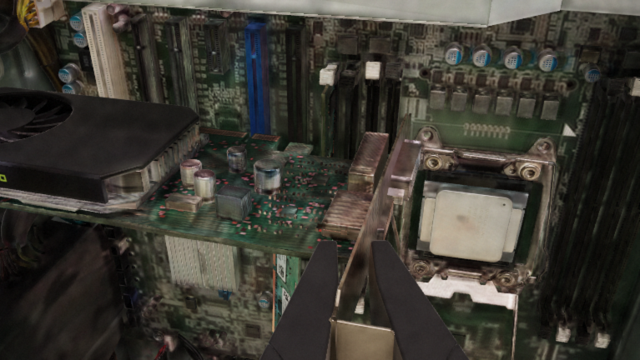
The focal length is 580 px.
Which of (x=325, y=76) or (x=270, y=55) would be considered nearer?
(x=325, y=76)

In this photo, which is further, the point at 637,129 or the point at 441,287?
the point at 441,287

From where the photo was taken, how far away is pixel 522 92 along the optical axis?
0.28m

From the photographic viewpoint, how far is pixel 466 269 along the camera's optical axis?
332 millimetres

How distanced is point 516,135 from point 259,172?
0.16 meters

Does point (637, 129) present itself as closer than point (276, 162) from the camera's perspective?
No

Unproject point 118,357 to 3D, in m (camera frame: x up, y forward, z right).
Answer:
(-0.134, 0.440, -0.152)

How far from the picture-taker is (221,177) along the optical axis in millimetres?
187

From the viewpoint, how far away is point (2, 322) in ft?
0.91

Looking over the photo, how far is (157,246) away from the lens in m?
0.38

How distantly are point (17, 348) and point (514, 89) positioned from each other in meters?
0.27

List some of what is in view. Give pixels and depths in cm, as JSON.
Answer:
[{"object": "gpu", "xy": [297, 205], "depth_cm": 17.2}, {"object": "silver cpu chip", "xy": [451, 224], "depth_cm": 30.8}]

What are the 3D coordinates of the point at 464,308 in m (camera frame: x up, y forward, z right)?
(-0.077, 0.350, 0.086)

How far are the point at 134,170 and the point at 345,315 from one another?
0.255 feet

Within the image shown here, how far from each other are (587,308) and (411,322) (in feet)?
0.84

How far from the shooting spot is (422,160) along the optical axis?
303 mm

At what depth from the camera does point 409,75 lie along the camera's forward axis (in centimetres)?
28.3

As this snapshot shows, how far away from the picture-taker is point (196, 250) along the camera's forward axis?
1.172 feet
